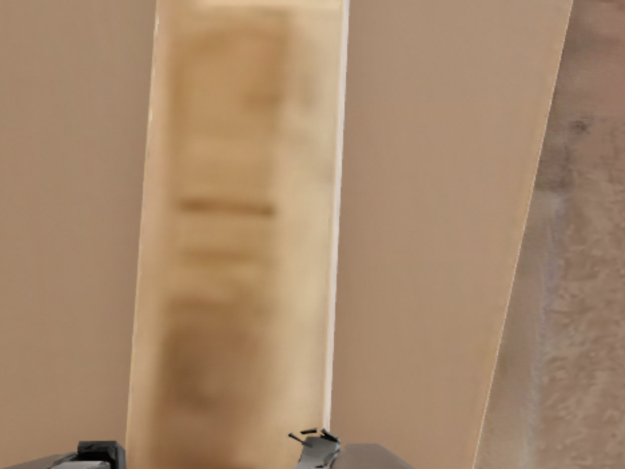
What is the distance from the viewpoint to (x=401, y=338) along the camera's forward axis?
138 millimetres

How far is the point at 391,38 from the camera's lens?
0.488 ft

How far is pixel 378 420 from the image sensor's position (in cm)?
13.6

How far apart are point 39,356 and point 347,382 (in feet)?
0.129

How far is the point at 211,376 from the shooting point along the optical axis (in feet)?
0.265

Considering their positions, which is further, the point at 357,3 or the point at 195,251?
the point at 357,3

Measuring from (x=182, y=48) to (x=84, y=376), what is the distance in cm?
6.4

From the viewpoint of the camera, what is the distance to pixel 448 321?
13.8cm

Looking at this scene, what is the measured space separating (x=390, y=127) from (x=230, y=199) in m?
0.064

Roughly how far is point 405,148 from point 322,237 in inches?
2.50

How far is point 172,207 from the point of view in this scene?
85 millimetres

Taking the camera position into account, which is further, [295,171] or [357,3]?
[357,3]

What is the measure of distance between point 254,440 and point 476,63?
81 mm

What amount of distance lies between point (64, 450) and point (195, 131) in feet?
0.218

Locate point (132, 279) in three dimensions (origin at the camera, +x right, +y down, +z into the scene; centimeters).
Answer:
(-2.3, 0.6, 14.4)

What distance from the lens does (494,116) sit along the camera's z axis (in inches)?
5.69

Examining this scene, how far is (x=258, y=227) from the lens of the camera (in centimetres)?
8.4

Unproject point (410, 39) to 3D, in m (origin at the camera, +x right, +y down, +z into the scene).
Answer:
(0.013, -0.027, 0.148)

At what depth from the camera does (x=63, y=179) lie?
0.148 m

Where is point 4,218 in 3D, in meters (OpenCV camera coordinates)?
(-0.040, -0.002, 0.148)

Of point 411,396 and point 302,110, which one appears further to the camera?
point 411,396
